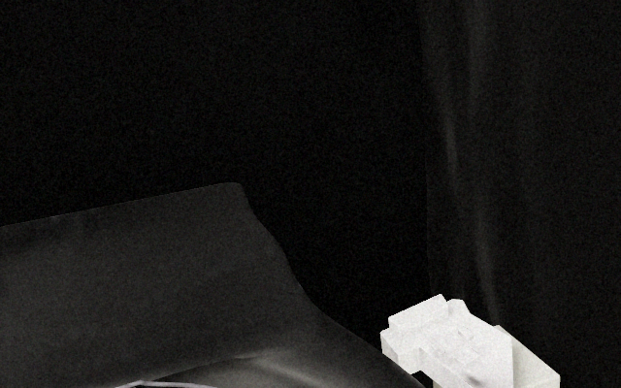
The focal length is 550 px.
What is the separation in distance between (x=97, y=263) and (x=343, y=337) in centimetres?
43.3

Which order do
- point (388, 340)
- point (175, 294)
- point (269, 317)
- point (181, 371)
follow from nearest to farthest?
point (181, 371), point (269, 317), point (175, 294), point (388, 340)

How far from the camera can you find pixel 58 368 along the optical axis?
0.608m

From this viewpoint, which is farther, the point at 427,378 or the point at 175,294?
the point at 427,378

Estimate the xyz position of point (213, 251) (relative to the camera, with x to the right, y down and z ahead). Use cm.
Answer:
(-14.8, 8.8, 84.8)

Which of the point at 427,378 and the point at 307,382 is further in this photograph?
the point at 427,378

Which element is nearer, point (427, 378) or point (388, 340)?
point (388, 340)

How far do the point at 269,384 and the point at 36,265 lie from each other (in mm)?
498

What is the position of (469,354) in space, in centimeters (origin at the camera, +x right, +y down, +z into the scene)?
(24.3, 24.6, 84.8)

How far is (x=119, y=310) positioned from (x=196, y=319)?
0.380 ft

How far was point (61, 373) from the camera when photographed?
0.598 m

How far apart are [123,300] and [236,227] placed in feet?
0.800

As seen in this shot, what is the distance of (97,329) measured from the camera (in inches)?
26.59

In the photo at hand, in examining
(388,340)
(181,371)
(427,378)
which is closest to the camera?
(181,371)

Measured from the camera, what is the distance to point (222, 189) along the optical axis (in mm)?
1131

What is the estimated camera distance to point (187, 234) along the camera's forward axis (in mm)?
928

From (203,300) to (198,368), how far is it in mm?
131

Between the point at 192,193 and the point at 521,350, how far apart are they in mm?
681

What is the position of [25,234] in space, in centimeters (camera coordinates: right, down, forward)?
(-52.8, 7.5, 102.7)

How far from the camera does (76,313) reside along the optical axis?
2.358 ft

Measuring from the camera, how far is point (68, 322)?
0.700m

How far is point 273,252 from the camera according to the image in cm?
81.8

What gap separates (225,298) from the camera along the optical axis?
708 millimetres
